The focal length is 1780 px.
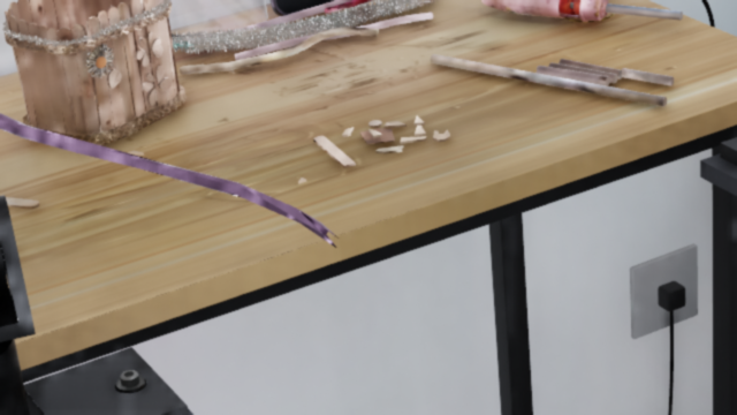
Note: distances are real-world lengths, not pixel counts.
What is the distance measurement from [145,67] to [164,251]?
0.212 metres

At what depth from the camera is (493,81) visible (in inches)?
51.37

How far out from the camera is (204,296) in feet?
3.513

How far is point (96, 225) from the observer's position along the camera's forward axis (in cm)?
114.7

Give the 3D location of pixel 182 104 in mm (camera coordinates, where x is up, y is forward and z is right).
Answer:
(76, 1318, -138)

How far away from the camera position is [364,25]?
141.2cm

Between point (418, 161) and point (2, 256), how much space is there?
15.26 inches

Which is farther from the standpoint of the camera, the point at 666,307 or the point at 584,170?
the point at 666,307

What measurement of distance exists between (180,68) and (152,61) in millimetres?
88

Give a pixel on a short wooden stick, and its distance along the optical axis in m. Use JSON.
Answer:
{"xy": [329, 148], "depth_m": 1.218}

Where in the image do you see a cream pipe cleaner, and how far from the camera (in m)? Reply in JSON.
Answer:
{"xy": [214, 68], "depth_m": 1.364}

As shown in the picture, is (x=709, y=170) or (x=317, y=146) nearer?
(x=709, y=170)

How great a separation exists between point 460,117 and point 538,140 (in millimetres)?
71

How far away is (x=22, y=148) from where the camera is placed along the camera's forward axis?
127.1 centimetres

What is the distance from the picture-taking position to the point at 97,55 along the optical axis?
1.234 meters

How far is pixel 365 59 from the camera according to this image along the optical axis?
53.79 inches

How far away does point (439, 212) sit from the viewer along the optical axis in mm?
1137

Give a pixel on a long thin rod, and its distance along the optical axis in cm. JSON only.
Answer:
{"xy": [498, 72], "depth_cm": 130.7}

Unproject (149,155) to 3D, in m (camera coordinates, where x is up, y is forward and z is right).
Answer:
(0.037, 1.240, -0.153)

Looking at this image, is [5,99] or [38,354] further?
[5,99]
